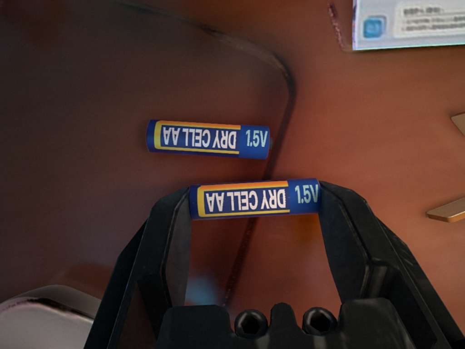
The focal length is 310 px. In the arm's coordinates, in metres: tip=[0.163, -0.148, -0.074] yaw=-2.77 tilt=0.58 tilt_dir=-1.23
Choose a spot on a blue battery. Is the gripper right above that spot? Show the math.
Blue battery: pixel (222, 136)
Spot straight below the gripper: (251, 187)
Gap right in the picture ≈ -0.011 m
Gap up in the picture ≈ 0.021 m
Picture right, in the arm's axes = (cos(yaw), sin(yaw)) = (cos(-2.77), sin(-2.77)) = (-0.932, -0.363)
Picture up, in the arm's axes = (-sin(yaw), cos(yaw)) = (0.363, -0.932)
Move = gap right × picture right + gap up × picture up = -0.011 × (-0.932, -0.363) + 0.021 × (0.363, -0.932) = (0.018, -0.016) m
Target = tip + move = (0.163, -0.148) + (0.018, -0.016) = (0.181, -0.164) m
Distance to move = √(0.018² + (-0.016)²) = 0.024 m
Lined up (within 0.02 m)? 0.024 ≥ 0.02, so no
